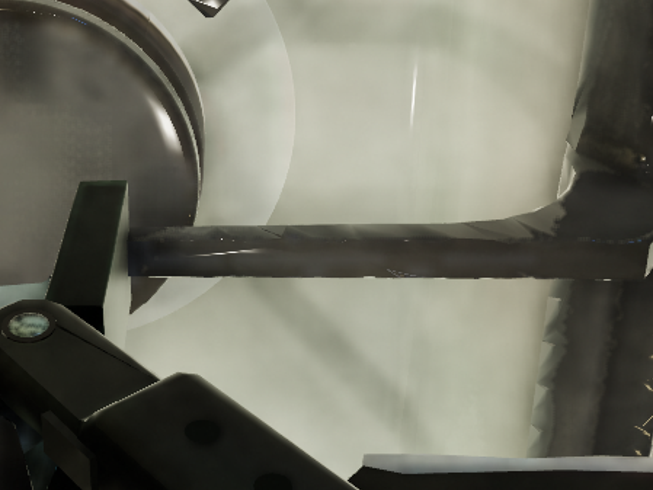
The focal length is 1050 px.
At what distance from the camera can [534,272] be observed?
0.162 meters

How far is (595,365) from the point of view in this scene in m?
0.197

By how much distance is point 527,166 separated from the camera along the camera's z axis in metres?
0.201

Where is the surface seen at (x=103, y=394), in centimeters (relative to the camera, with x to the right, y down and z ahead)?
(-2.2, 1.5, 10.3)

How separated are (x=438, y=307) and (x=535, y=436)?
0.032m

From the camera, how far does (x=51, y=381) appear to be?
0.105 metres

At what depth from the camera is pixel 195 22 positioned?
19.2cm

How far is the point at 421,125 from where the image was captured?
0.211 m

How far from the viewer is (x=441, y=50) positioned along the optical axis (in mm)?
202

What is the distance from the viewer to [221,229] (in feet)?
0.517

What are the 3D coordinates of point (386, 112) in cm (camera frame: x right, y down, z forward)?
(1.2, -2.6, 20.9)

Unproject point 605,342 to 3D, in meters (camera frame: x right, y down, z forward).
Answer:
(0.048, 0.016, 0.194)

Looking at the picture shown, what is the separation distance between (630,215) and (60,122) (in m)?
0.092

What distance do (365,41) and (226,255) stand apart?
6.5 cm

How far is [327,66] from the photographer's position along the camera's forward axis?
20.3cm
